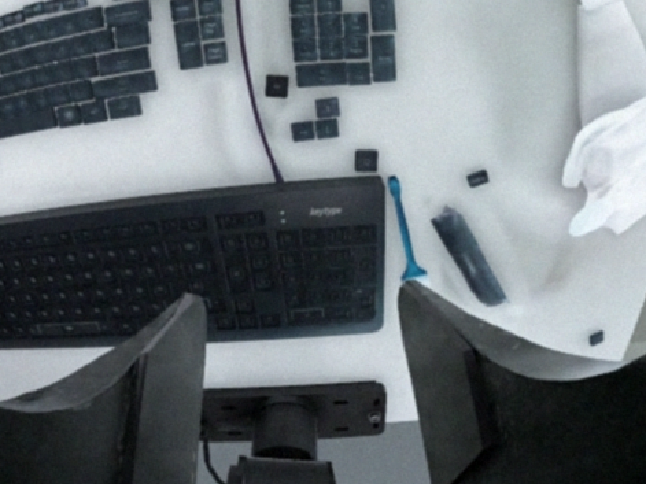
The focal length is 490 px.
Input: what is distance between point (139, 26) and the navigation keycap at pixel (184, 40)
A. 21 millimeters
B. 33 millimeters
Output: B. 33 millimeters
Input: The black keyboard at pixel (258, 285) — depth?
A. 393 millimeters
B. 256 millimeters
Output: A. 393 millimeters
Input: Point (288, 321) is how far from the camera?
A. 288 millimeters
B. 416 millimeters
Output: B. 416 millimeters
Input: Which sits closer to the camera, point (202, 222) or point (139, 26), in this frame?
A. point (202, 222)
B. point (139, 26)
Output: B. point (139, 26)
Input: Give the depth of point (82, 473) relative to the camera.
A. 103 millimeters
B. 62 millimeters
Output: B. 62 millimeters
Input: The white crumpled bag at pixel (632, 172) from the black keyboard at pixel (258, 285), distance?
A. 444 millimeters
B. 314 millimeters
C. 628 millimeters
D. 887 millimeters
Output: B. 314 millimeters
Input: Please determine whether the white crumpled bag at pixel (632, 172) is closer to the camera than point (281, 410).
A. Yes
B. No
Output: A. Yes
